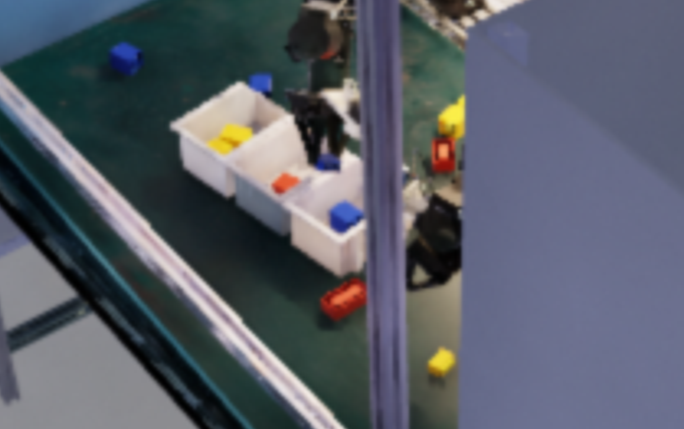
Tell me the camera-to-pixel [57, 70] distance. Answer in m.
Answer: 3.04 metres
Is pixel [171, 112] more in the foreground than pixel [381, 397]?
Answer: no
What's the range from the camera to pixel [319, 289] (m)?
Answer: 2.66 metres
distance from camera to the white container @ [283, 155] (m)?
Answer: 2.82 metres
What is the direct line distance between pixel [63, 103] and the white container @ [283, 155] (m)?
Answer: 0.39 metres
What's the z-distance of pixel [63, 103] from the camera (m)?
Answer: 2.98 metres
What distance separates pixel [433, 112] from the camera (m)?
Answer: 2.93 metres
